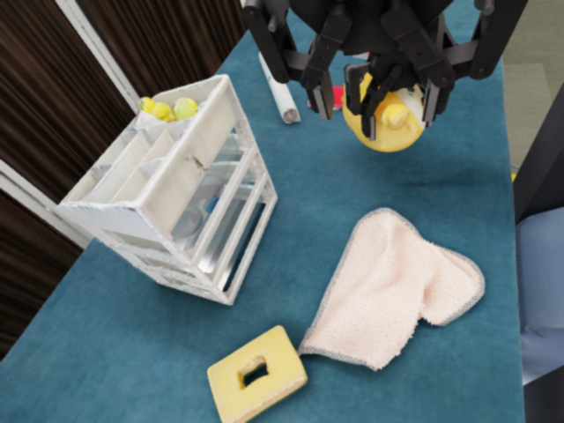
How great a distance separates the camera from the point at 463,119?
2.001 ft

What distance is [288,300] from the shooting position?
47.0 centimetres

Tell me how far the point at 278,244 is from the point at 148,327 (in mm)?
234

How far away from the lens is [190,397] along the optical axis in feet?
1.377

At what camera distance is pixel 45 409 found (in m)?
0.451

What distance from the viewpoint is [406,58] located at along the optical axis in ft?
1.292

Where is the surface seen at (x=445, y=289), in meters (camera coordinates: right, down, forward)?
(0.210, 0.100, 0.419)

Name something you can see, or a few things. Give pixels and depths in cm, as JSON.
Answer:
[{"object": "yellow sponge", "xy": [224, 391], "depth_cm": 38.4}, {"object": "white drawer organizer", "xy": [157, 192], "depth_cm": 32.6}, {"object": "pink washcloth", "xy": [382, 316], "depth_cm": 39.9}]

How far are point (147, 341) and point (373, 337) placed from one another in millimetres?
322

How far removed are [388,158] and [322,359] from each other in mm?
366

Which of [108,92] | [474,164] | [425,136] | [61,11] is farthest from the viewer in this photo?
[108,92]

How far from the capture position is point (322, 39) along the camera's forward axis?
17.8 centimetres

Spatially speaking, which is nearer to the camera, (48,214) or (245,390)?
(245,390)

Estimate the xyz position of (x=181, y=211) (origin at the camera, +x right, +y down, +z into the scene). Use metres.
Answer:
(-0.112, 0.000, 0.362)

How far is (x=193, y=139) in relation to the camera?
0.367m

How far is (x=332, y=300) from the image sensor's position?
1.471 ft

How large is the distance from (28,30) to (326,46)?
93.9 cm

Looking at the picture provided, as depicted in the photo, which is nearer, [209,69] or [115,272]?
[115,272]
